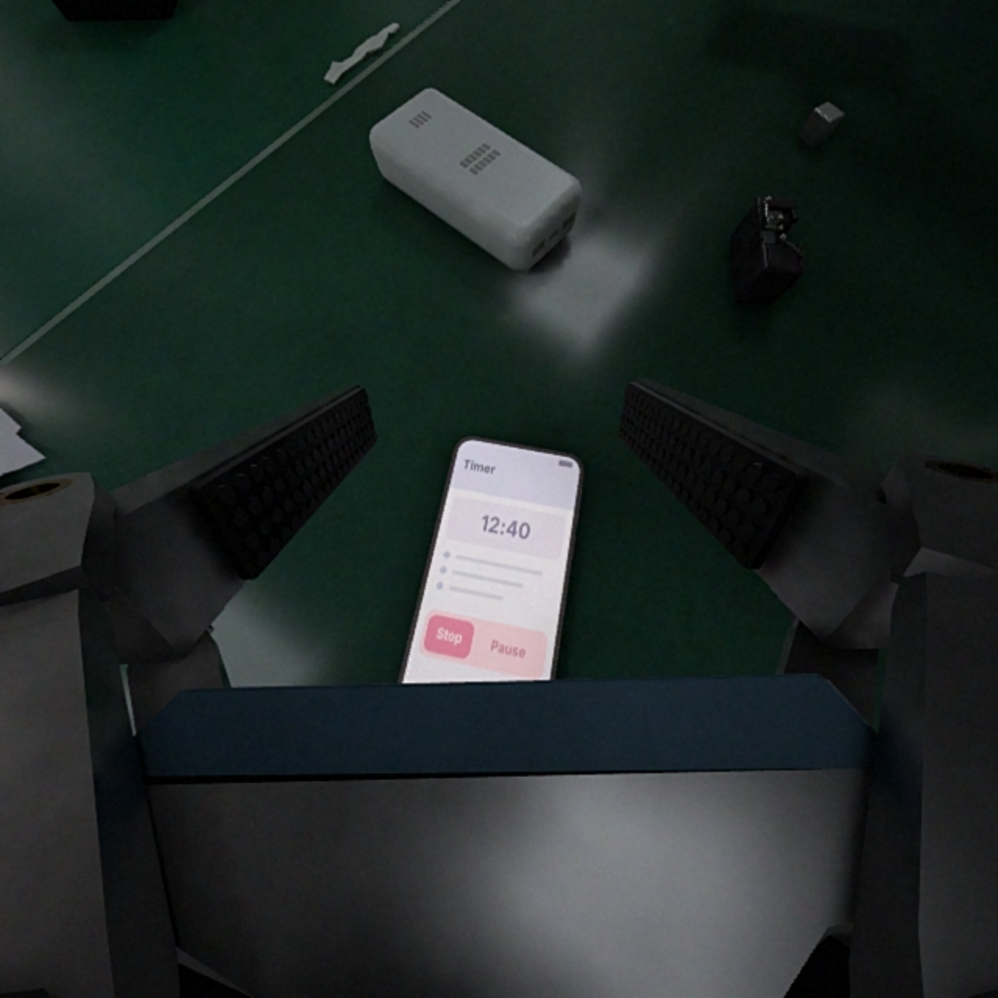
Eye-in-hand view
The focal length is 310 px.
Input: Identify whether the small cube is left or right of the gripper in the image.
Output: To grasp the small cube, the jaws have to slide right.
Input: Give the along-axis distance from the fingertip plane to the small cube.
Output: Looking down the gripper's axis, the fingertips are behind the small cube by 0.219 m.
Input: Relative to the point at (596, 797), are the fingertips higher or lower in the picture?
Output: The fingertips are higher in the picture.
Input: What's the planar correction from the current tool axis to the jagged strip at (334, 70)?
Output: The sideways and vertical offset from the gripper's axis to the jagged strip at (334, 70) is 0.138 m left and 0.209 m up.
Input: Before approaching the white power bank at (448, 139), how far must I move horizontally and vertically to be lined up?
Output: You point straight at the white power bank after moving 0.031 m left and 0.132 m up.
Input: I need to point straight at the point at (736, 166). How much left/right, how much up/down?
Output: In the plane perpendicular to the gripper's axis, the tool must move to align with the point at (736, 166) by 0.192 m right and 0.129 m up.
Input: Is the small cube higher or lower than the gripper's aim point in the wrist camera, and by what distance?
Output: In the end effector frame, the vertical misalignment between the approach axis and the small cube is 0.157 m up.
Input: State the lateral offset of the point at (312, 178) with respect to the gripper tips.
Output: The lateral shift required before the jaws line up with the point at (312, 178) is 0.144 m left.
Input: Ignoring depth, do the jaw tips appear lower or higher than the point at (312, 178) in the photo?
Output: The jaw tips are lower in the photo.
